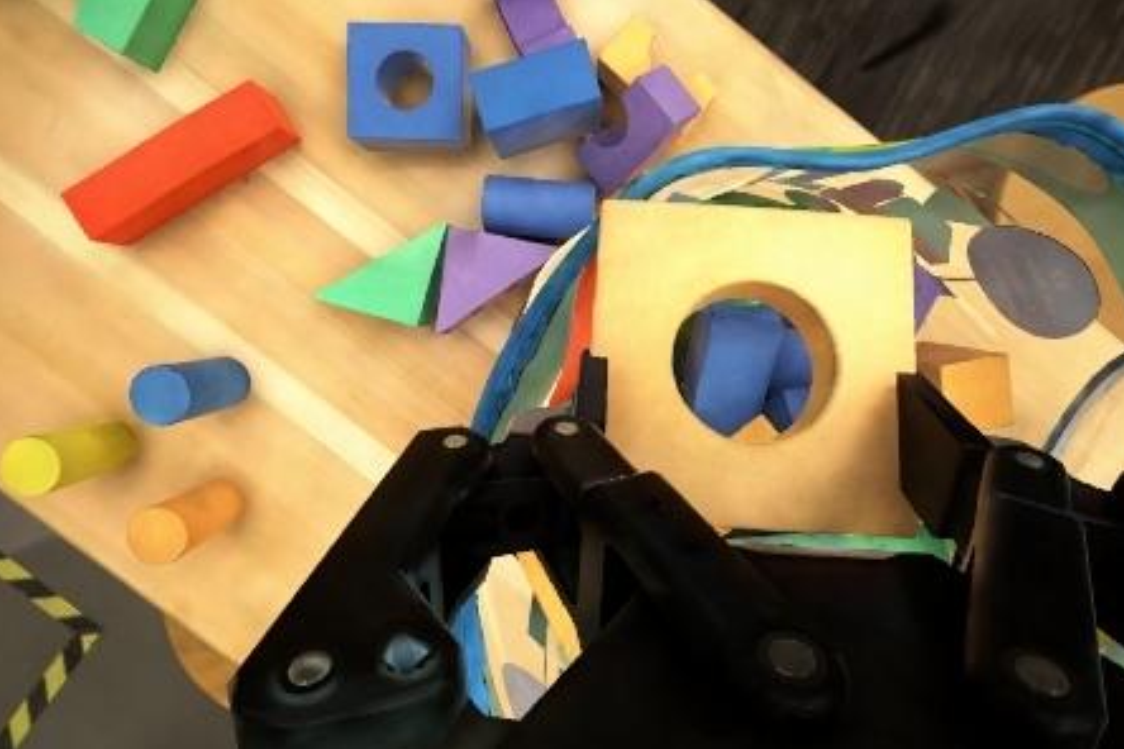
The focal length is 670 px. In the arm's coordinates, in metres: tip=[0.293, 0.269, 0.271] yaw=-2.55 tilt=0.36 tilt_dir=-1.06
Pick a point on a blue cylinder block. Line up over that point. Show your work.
Blue cylinder block: at (553, 218)
Spot straight below the gripper: (654, 342)
Offset right in the image ≈ -0.065 m
Offset up in the image ≈ 0.077 m
Image right, in the arm's axes = (cos(yaw), sin(yaw)) = (cos(-2.55), sin(-2.55)) = (-0.830, -0.558)
Image up, in the arm's axes = (-sin(yaw), cos(yaw)) = (0.558, -0.830)
Move = offset right · image right + offset up · image up = -0.065 · (-0.830, -0.558) + 0.077 · (0.558, -0.830) = (0.097, -0.028) m
Target = tip + move = (0.293, 0.269) + (0.097, -0.028) = (0.390, 0.241) m
Distance to move = √(0.097² + (-0.028)²) = 0.101 m
Lined up to begin with (within 0.02 m)? 0.101 ≥ 0.02, so no
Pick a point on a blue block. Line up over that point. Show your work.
Blue block: at (517, 105)
Spot straight below the gripper: (654, 342)
Offset right in the image ≈ -0.087 m
Offset up in the image ≈ 0.137 m
Image right, in the arm's axes = (cos(yaw), sin(yaw)) = (cos(-2.55), sin(-2.55)) = (-0.830, -0.558)
Image up, in the arm's axes = (-sin(yaw), cos(yaw)) = (0.558, -0.830)
Move = offset right · image right + offset up · image up = -0.087 · (-0.830, -0.558) + 0.137 · (0.558, -0.830) = (0.149, -0.065) m
Target = tip + move = (0.293, 0.269) + (0.149, -0.065) = (0.442, 0.204) m
Distance to move = √(0.149² + (-0.065)²) = 0.163 m
Lined up to begin with (within 0.02 m)? 0.163 ≥ 0.02, so no
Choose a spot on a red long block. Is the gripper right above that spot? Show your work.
Red long block: at (221, 132)
Spot straight below the gripper: (654, 342)
Offset right in the image ≈ -0.287 m
Offset up in the image ≈ 0.120 m
Image right, in the arm's axes = (cos(yaw), sin(yaw)) = (cos(-2.55), sin(-2.55)) = (-0.830, -0.558)
Image up, in the arm's axes = (-sin(yaw), cos(yaw)) = (0.558, -0.830)
Move = offset right · image right + offset up · image up = -0.287 · (-0.830, -0.558) + 0.120 · (0.558, -0.830) = (0.305, 0.061) m
Target = tip + move = (0.293, 0.269) + (0.305, 0.061) = (0.598, 0.330) m
Distance to move = √(0.305² + 0.061²) = 0.311 m
Lined up (within 0.02 m)? 0.311 ≥ 0.02, so no
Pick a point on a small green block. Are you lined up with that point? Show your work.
Small green block: at (403, 287)
Spot straight below the gripper: (654, 342)
Offset right in the image ≈ -0.164 m
Offset up in the image ≈ 0.026 m
Image right, in the arm's axes = (cos(yaw), sin(yaw)) = (cos(-2.55), sin(-2.55)) = (-0.830, -0.558)
Image up, in the arm's axes = (-sin(yaw), cos(yaw)) = (0.558, -0.830)
Move = offset right · image right + offset up · image up = -0.164 · (-0.830, -0.558) + 0.026 · (0.558, -0.830) = (0.151, 0.070) m
Target = tip + move = (0.293, 0.269) + (0.151, 0.070) = (0.444, 0.339) m
Distance to move = √(0.151² + 0.070²) = 0.166 m
Lined up (within 0.02 m)? 0.166 ≥ 0.02, so no
